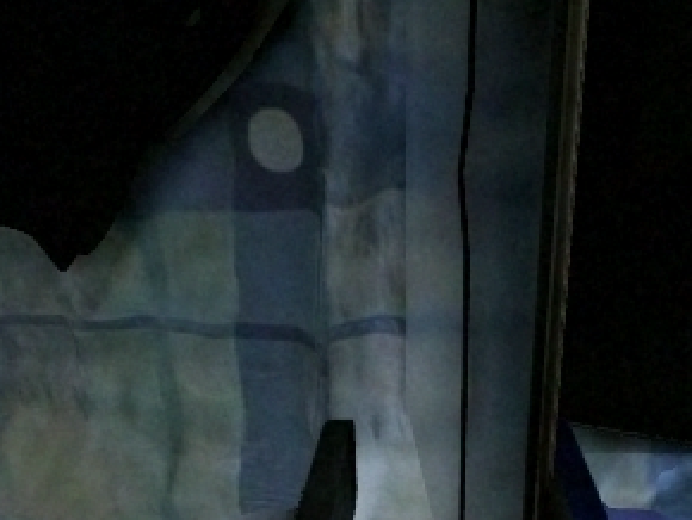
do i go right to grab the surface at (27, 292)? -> No.
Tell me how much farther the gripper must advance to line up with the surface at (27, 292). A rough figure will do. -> I'd say 29 centimetres.
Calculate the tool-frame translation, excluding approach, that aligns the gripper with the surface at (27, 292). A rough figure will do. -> It's 28 centimetres left and 5 centimetres down.
